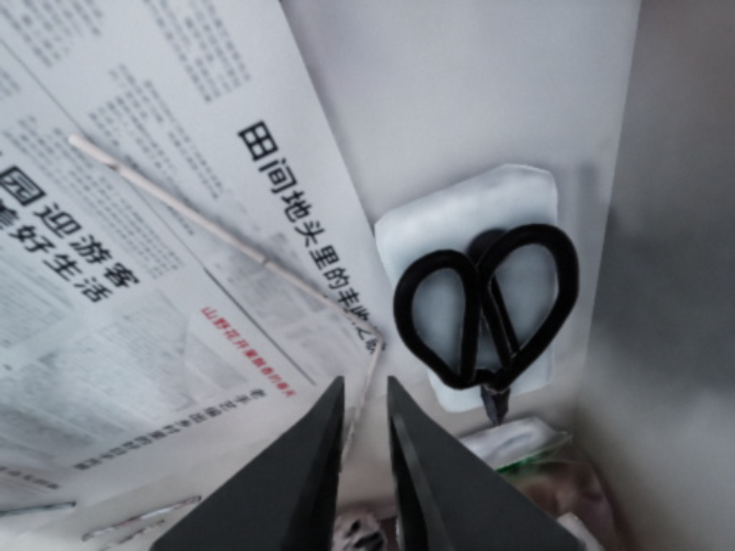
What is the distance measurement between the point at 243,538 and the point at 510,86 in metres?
0.15

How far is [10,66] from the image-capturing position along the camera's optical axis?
88 mm

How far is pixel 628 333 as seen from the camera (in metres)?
0.15

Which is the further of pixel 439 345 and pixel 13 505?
pixel 13 505

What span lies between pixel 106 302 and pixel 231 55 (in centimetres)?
13.7

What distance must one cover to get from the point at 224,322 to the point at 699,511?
0.965ft

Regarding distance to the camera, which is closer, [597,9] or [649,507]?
[597,9]

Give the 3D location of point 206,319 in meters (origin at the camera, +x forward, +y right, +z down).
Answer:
(0.149, -0.092, 0.025)

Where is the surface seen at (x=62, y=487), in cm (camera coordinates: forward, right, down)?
(22.8, -26.7, 18.5)

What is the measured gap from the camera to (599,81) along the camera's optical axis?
10.8 centimetres

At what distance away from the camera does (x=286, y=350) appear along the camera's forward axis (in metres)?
0.17

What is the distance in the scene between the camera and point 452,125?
11.1 centimetres

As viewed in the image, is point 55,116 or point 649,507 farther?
point 649,507

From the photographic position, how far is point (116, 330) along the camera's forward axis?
14.8cm

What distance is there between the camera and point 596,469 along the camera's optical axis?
24.9 cm

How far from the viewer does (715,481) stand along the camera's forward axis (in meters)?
0.13

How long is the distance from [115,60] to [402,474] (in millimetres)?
169
